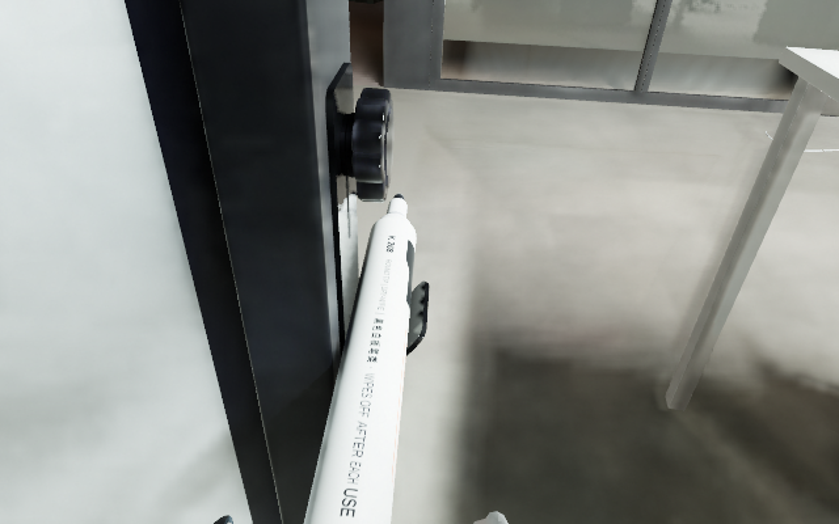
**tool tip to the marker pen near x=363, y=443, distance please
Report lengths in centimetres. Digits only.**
1.9

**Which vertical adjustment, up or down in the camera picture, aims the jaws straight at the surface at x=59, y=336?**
up

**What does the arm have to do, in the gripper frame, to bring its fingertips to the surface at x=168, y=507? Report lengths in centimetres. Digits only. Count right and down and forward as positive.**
-8.0, 6.4, 8.1

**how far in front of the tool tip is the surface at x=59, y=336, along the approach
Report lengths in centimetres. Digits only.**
5.6

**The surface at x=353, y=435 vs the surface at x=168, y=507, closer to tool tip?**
surface at x=353, y=435

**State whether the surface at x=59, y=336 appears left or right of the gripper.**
left

